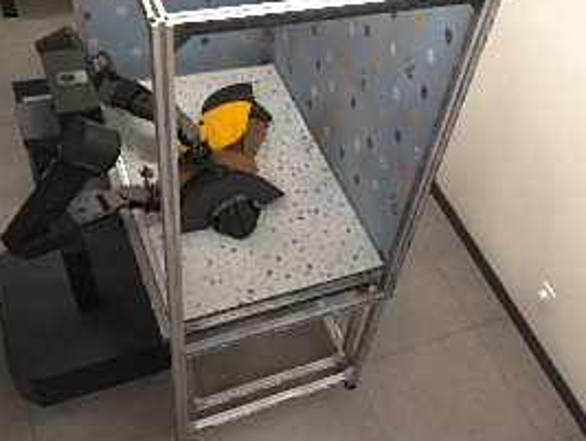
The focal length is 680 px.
Of the two, pixel x=400, y=343 and pixel x=205, y=292, which one is farther back?
Answer:
Pixel x=400, y=343 is farther.
how far is it pixel x=470, y=62 to pixel x=148, y=126
No need to be exact.
Answer:
Straight line: 5 ft.
Does pixel x=470, y=62 appear closer to the camera than pixel x=541, y=371 in this picture?
Answer:
Yep
Compute the norm of the vector from pixel x=205, y=292 to pixel x=541, y=371. No need to be exact.
Answer:
It comes to 5 ft.
Tell me the distance from the camera to pixel x=152, y=317. No need to be exact.
Answer:
It's 9 ft away.
Find the distance between pixel x=148, y=126 and the camera. No need to be exact.
Answer:
Around 9 ft.
If you measured straight from pixel x=554, y=264 to pixel x=152, y=317 with a ruler, what would you get? No need to be exact.
Answer:
It's about 5 ft.
